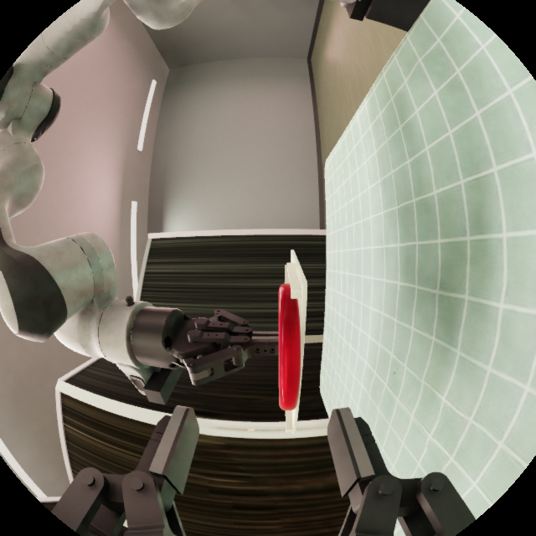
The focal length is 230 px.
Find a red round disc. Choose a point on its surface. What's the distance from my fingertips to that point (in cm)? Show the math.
Where the fingertips would meet: pixel (262, 425), depth ≈ 8.4 cm
Red round disc: pixel (286, 371), depth ≈ 11.7 cm
Ahead = object depth − fingertip depth = 11.7 − 8.4 = 3.3 cm
Right of the fingertips ≈ 1.3 cm
Down from the fingertips ≈ -1.3 cm
Total distance = √(ahead² + right² + down²) = √(3.3² + 1.3² + (-1.3)²) = 3.8 cm
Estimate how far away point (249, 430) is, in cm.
54.1
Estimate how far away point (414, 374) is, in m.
0.192
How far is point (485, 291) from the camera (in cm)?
11.0
